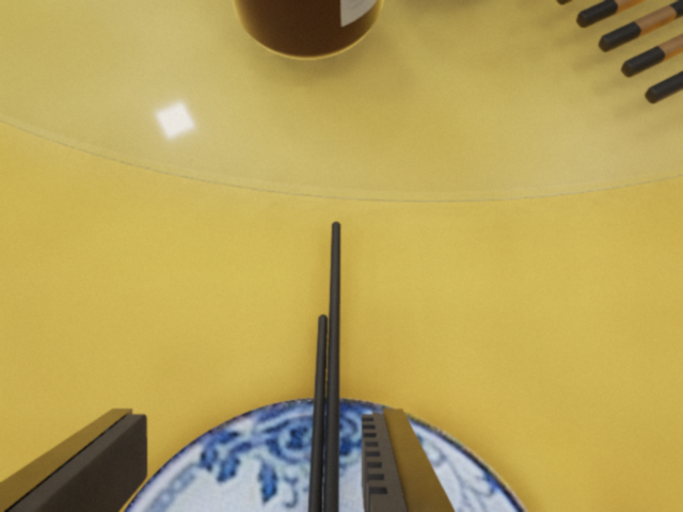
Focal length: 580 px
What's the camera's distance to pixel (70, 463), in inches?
3.1 in.
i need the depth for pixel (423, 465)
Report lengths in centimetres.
7.7 cm.
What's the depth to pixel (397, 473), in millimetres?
75 mm.
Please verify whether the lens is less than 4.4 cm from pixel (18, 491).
No.
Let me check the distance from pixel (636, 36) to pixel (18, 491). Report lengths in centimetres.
30.4 cm.
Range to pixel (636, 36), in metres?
0.277 m.
